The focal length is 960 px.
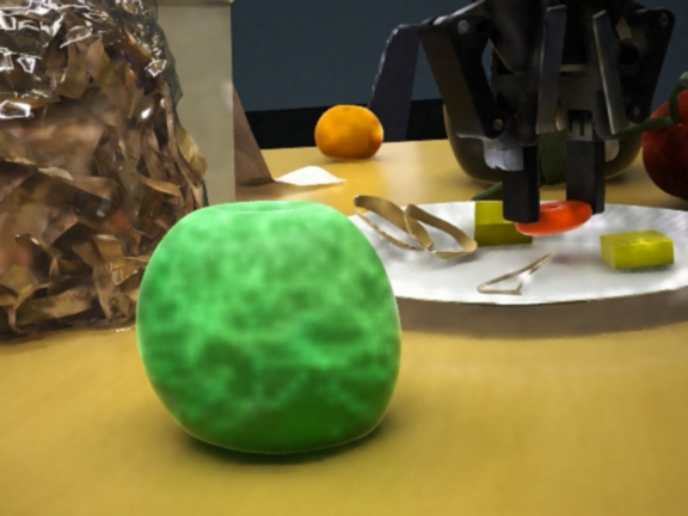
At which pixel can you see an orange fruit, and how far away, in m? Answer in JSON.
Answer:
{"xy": [342, 121], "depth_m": 1.024}

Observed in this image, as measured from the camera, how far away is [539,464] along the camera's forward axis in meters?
0.255

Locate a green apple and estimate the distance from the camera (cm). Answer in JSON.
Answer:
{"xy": [259, 306], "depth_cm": 25.2}

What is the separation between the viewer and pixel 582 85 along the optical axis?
0.473 metres

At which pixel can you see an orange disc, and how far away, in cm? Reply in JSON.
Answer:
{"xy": [557, 215], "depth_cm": 46.7}

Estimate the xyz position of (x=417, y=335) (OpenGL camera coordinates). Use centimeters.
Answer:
(2.9, -3.1, -38.0)

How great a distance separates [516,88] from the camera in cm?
45.5

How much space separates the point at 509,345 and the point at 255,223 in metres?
0.136

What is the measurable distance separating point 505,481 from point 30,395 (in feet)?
0.583

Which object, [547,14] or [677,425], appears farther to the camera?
[547,14]

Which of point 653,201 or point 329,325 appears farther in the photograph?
point 653,201

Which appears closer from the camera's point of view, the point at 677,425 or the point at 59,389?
the point at 677,425

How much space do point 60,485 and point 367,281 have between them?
0.101 metres

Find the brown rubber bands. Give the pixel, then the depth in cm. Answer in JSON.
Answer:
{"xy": [380, 203], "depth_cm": 53.8}

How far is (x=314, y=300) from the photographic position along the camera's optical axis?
0.255m

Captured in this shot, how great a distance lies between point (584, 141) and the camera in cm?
48.1

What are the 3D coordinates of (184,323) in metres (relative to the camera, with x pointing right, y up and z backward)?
(-0.043, -0.018, -0.259)

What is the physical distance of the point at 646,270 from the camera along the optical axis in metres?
0.452

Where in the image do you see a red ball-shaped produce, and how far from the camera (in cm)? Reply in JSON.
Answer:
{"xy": [676, 157], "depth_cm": 59.9}

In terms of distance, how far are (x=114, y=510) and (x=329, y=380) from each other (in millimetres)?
65

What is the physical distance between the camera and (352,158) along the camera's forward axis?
1.036m

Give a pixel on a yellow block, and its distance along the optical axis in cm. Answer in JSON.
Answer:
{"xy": [650, 247], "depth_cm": 44.8}

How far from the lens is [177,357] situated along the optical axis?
0.861 feet
